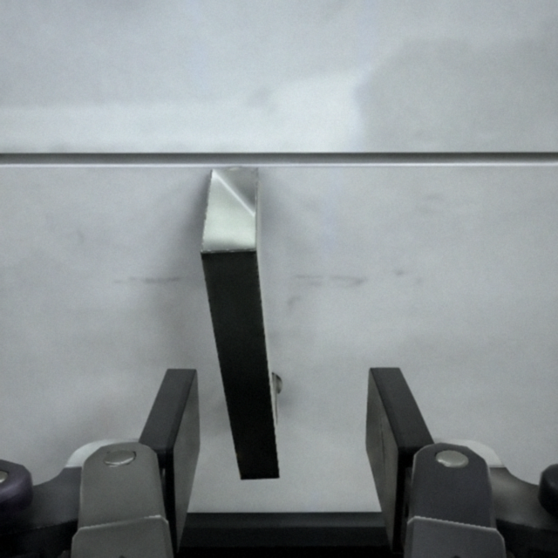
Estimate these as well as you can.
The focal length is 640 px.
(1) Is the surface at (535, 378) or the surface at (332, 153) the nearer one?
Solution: The nearer one is the surface at (332, 153).
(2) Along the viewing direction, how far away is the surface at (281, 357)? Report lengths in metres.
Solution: I'd estimate 0.199 m.
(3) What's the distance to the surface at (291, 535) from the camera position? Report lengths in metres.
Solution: The depth is 0.260 m.
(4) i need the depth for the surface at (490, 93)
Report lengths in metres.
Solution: It's roughly 0.142 m from the lens.
